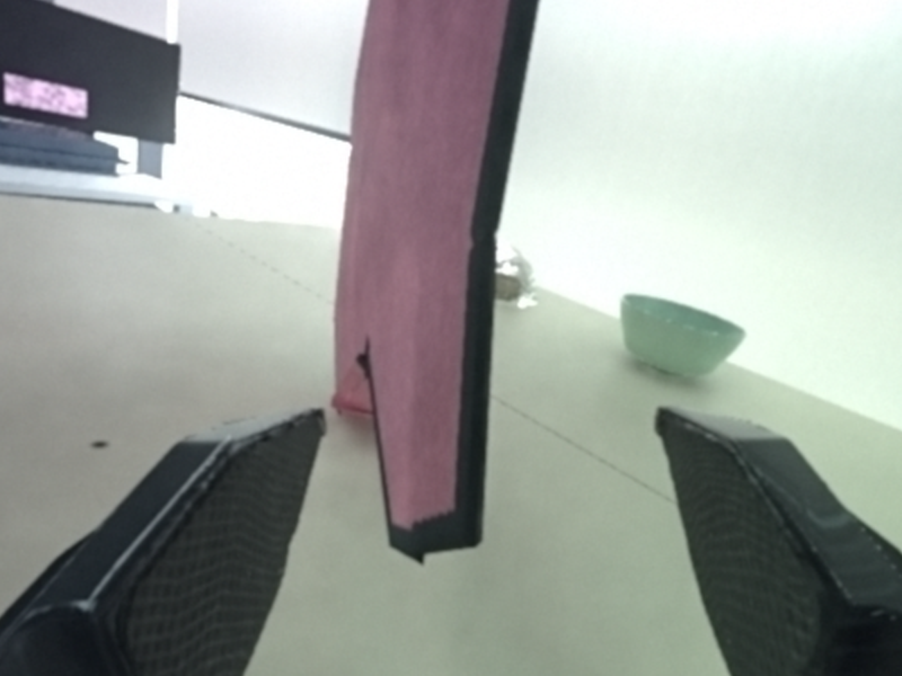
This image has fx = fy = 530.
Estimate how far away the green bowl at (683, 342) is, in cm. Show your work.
Actual size: about 11.4 cm
Edges: (620, 320), (729, 356)
Apparent size = sqrt((729 - 620)^2 + (356 - 320)^2) = 115 px
Depth = focal length * actual size / apparent size = 530 * 11.4 / 115 = 52.5 cm
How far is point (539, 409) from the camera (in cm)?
39.8
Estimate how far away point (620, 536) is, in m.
0.271
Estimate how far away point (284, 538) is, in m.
0.081
